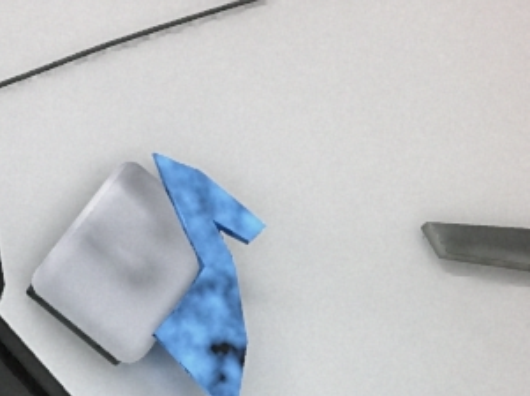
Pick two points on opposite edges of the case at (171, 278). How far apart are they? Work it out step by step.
Actual span ~ 10.9 cm
Edges: (82, 210), (246, 337)
Span in the image = sqrt((246 - 82)**2 + (337 - 210)**2) = 207 px
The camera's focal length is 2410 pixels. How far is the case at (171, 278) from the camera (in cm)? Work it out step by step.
Distance from the camera = focal length * actual span / span in the image = 2410 * 10.9 / 207 = 126.9 cm
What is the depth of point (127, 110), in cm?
133.2
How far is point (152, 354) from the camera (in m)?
1.292
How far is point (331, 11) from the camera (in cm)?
139.8
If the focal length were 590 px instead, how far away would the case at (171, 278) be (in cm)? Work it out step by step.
Distance from the camera = focal length * actual span / span in the image = 590 * 10.9 / 207 = 31.1 cm
